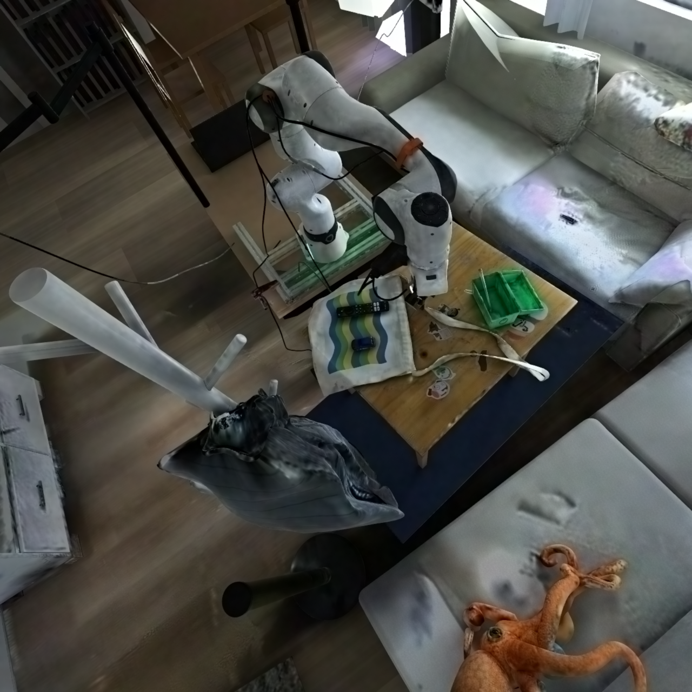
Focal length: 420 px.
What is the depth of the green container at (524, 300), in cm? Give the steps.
Real size: about 15.9 cm
Opposite edges: (479, 305), (531, 286)
Size in pixels = sqrt((531 - 479)^2 + (305 - 286)^2) = 55 px
Distance from the camera = focal length * real size / size in pixels = 420 * 15.9 / 55 = 121.4 cm
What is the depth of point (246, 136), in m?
1.891
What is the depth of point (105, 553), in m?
2.008
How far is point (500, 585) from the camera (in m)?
1.306
